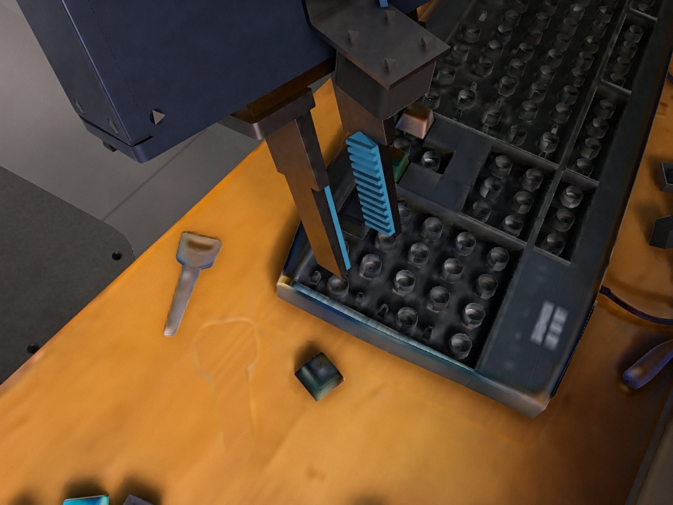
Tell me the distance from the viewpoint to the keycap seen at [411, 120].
361 mm
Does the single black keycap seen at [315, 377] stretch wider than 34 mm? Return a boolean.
false
